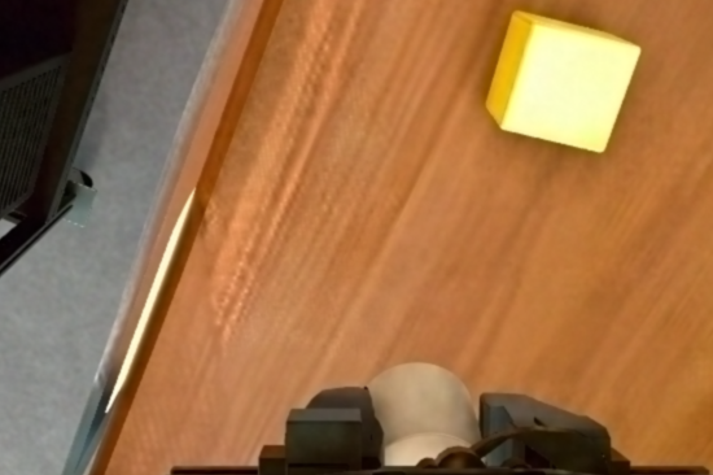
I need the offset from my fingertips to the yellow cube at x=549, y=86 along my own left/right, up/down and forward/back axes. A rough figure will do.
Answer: right: 4 cm, up: 9 cm and forward: 2 cm
